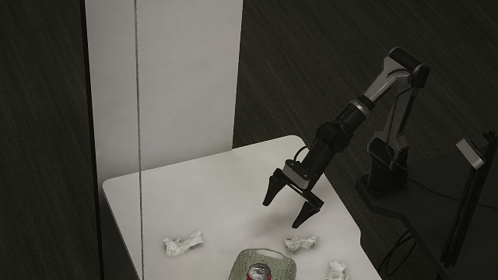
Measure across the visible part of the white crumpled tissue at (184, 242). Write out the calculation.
Physical span ≈ 9.2 cm
Opposite edges: (166, 247), (202, 239)
Apparent span = √((202 - 166)² + (247 - 239)²) = 37 px
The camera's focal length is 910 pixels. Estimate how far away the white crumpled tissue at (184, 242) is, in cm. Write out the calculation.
Depth = focal length × physical span / apparent span = 910 × 9.2 / 37 = 226.3 cm
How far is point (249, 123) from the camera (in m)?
3.779
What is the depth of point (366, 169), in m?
3.627
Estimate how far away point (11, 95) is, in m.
3.805
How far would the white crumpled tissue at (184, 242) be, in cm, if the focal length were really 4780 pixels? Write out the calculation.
Depth = focal length × physical span / apparent span = 4780 × 9.2 / 37 = 1188.5 cm
